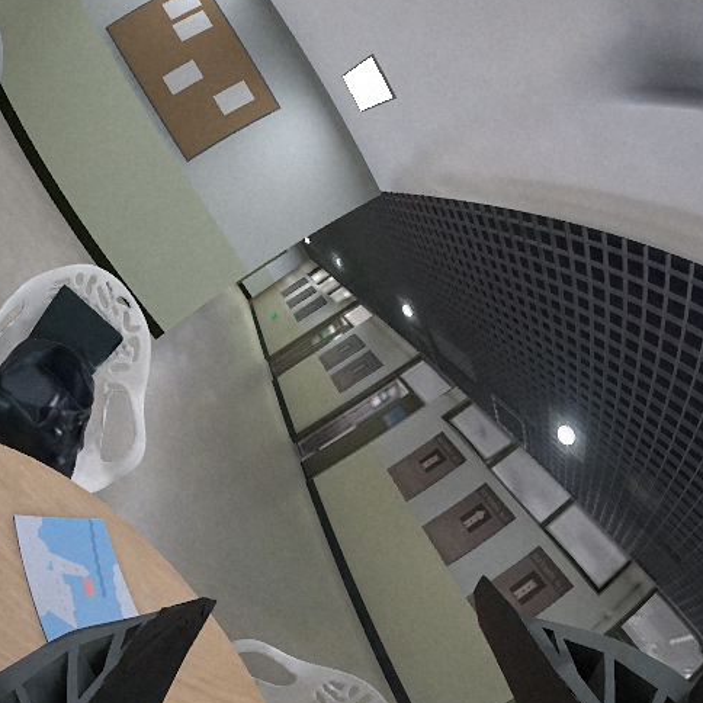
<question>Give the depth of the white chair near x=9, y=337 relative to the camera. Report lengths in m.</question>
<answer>0.775</answer>
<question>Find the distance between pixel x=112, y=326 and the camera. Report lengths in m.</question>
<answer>1.077</answer>
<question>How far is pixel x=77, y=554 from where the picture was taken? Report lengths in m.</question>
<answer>0.404</answer>
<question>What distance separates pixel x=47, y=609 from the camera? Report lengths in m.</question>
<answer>0.279</answer>
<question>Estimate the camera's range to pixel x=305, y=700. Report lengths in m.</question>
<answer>0.813</answer>
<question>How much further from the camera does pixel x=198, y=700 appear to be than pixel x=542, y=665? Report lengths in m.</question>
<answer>0.334</answer>
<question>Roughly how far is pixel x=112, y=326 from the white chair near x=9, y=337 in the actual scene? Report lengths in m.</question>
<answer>0.390</answer>
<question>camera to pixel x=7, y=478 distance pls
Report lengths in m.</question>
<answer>0.356</answer>
